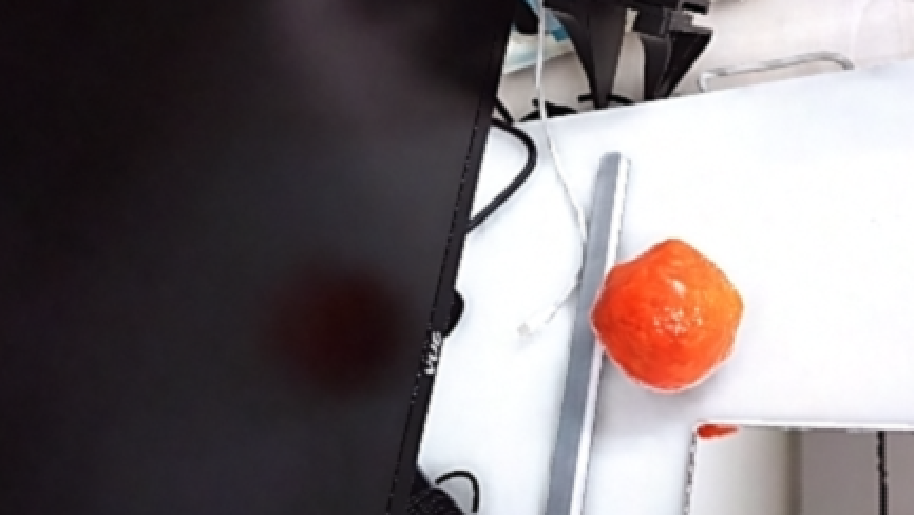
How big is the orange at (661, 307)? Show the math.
Actual size ≈ 6.9 cm
Opposite edges: (623, 261), (714, 371)
Apparent size = √((714 − 623)² + (371 − 261)²) = 143 px
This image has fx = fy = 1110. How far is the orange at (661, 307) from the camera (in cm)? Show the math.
Depth = focal length × actual size ÷ apparent size = 1110 × 6.9 ÷ 143 = 53.6 cm
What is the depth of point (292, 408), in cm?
44.5
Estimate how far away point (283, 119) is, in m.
0.46
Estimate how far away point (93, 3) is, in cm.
37.3
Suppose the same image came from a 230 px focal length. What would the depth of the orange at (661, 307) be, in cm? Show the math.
Depth = focal length × actual size ÷ apparent size = 230 × 6.9 ÷ 143 = 11.1 cm
